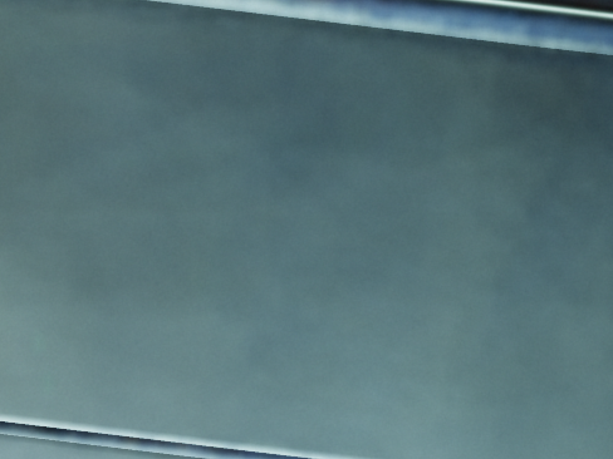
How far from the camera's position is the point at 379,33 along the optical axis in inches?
1.87

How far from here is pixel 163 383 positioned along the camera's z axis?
0.244ft

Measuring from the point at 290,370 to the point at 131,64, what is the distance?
0.093 ft

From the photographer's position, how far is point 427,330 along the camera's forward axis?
0.066 metres

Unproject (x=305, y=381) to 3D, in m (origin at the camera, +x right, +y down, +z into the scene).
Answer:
(0.000, 0.010, 0.072)

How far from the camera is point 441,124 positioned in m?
0.052

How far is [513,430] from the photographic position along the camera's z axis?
76 mm

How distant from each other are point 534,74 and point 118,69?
0.019 m

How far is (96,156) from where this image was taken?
55 mm

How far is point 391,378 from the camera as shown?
71mm

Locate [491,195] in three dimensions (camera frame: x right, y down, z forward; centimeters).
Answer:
(1.0, -0.2, 5.5)

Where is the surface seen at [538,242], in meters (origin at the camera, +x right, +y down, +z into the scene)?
(0.013, 0.001, 0.058)

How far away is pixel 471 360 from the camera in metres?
0.068

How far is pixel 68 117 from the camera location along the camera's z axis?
0.053m

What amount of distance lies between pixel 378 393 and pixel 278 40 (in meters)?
0.032

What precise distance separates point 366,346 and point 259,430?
0.015 meters
